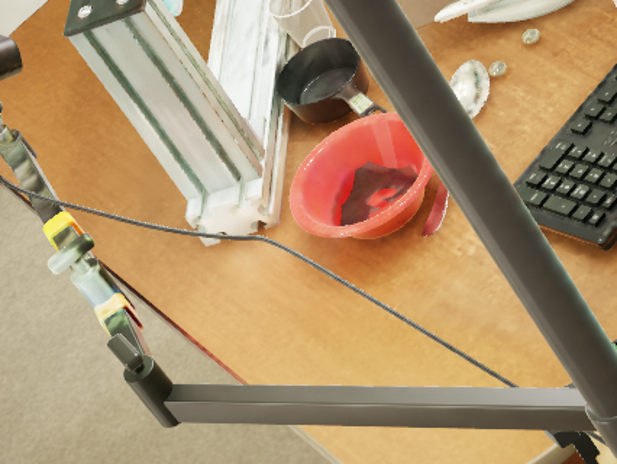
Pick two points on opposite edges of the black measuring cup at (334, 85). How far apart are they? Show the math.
Actual span ~ 8.1 cm
Edge pixels: (290, 108), (366, 69)
Apparent span = sqrt((366 - 290)**2 + (108 - 69)**2) = 85 px
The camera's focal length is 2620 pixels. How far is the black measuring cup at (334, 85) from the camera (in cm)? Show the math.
Depth = focal length * actual span / apparent span = 2620 * 8.1 / 85 = 249.7 cm
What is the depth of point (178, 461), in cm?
346.6
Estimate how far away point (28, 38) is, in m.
2.840
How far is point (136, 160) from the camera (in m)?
2.608
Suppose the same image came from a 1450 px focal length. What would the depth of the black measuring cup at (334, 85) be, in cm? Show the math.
Depth = focal length * actual span / apparent span = 1450 * 8.1 / 85 = 138.2 cm
